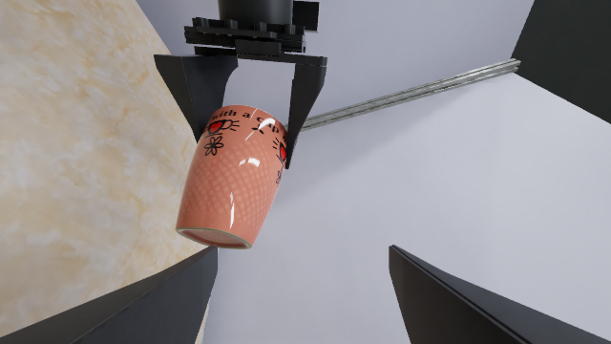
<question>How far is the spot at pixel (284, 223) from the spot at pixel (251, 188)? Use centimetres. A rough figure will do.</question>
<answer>Roughly 41 centimetres.</answer>
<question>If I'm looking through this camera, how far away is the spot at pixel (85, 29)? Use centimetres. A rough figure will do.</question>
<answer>Roughly 32 centimetres.</answer>
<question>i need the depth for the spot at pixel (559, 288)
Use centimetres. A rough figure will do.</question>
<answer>Roughly 33 centimetres.</answer>
